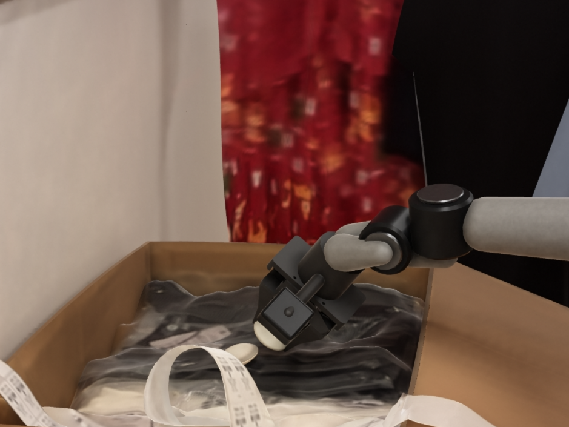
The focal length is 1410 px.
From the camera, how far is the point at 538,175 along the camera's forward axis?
1781mm

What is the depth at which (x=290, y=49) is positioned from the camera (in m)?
1.817

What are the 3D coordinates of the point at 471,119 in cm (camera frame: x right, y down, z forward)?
(23.5, -11.8, 178.0)

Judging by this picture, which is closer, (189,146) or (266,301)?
(266,301)

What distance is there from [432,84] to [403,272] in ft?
0.792

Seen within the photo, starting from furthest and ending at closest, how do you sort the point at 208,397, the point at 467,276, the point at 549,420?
the point at 467,276, the point at 208,397, the point at 549,420

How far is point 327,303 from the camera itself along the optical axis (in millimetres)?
1474

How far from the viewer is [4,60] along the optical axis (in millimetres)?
1390

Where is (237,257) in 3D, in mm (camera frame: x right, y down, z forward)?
(-60, 56, 1785)

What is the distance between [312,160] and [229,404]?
25.78 inches

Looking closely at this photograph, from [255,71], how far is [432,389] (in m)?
0.668

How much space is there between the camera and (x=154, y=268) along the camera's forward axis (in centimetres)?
181.1

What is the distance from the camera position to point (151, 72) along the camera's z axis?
1902 mm

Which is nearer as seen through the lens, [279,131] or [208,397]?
[208,397]

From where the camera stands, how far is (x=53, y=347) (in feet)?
4.891

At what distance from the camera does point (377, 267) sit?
56.02 inches

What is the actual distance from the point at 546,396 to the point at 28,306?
21.48 inches
